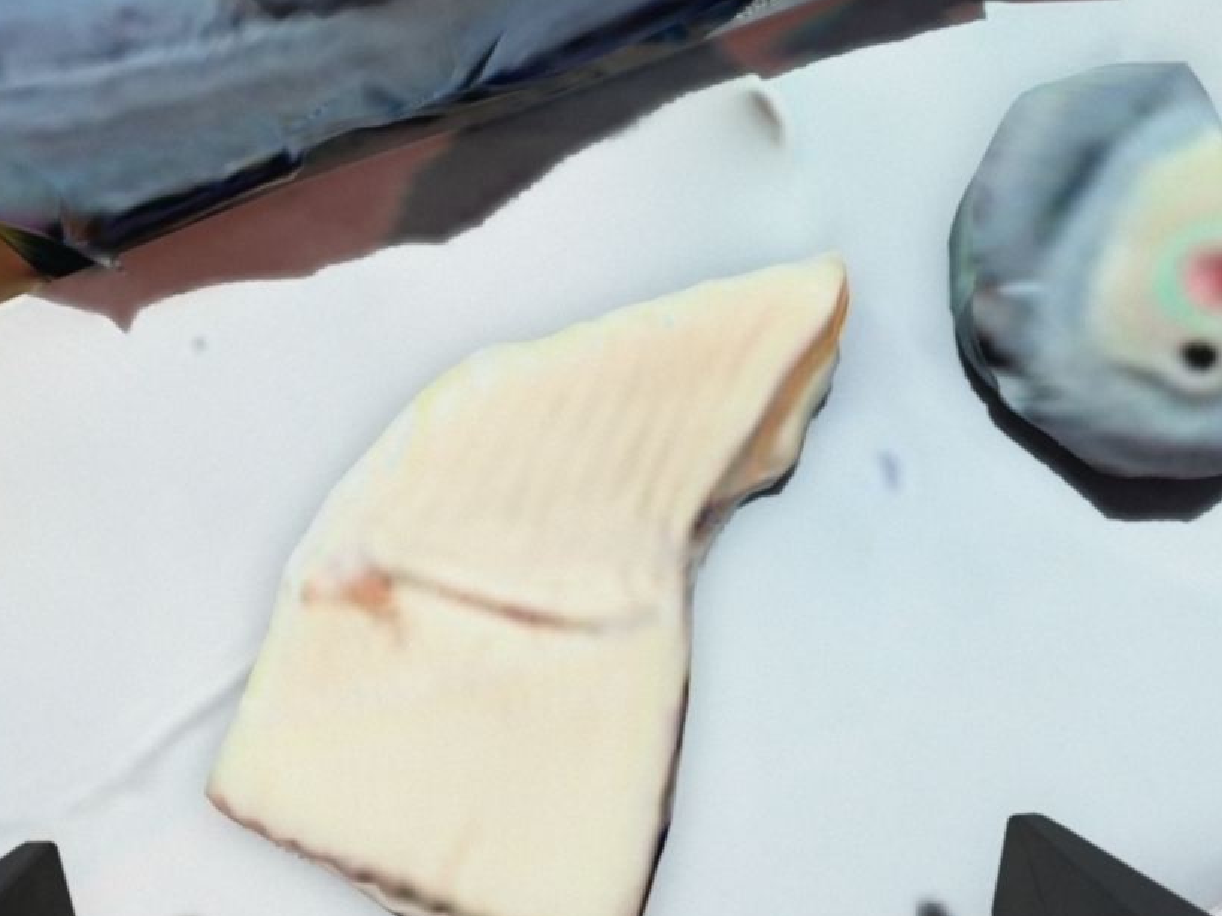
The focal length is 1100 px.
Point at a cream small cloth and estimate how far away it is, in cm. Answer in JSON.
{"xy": [519, 728], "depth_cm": 14.2}
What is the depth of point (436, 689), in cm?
14.3
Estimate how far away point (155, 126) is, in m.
0.148
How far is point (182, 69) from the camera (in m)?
0.144
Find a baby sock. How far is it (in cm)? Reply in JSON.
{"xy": [1136, 187], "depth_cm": 14.5}
